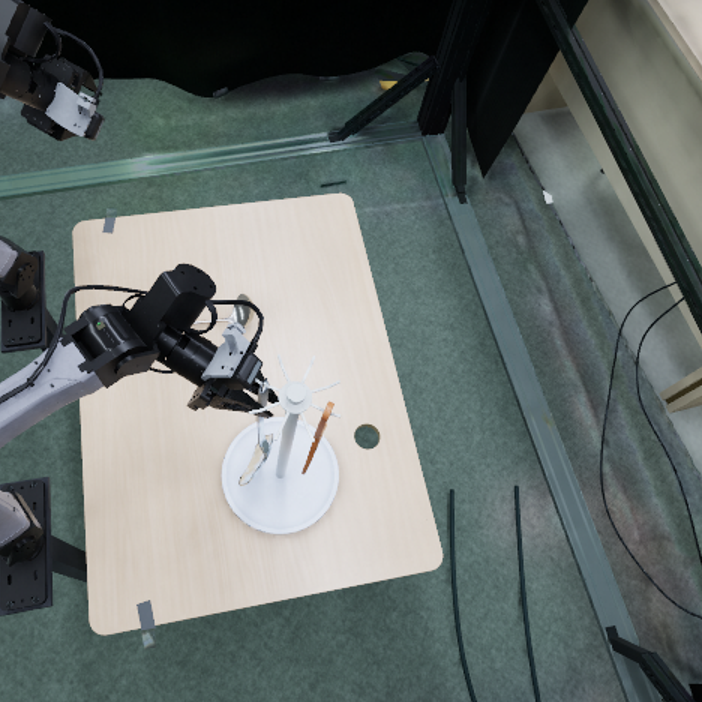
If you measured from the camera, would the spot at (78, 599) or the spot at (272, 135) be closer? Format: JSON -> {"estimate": "spot at (78, 599)"}
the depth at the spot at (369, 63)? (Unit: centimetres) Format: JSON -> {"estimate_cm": 235}
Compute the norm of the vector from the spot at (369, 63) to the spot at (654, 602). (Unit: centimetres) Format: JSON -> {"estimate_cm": 194}
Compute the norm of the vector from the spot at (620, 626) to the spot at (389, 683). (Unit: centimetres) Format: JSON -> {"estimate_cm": 61}
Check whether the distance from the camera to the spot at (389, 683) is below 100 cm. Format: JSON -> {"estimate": false}
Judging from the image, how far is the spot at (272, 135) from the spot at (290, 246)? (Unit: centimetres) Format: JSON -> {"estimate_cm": 104}
